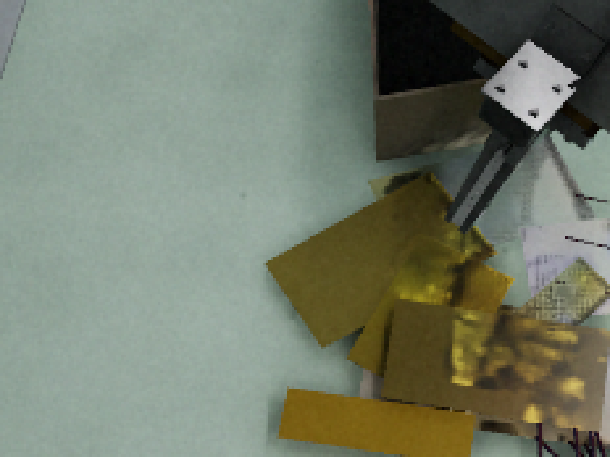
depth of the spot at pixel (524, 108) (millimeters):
526
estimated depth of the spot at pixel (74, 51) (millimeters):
746
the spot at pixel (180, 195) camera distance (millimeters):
696
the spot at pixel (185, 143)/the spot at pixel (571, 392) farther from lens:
spot at pixel (185, 143)
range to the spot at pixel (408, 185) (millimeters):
686
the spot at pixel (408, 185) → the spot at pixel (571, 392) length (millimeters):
137
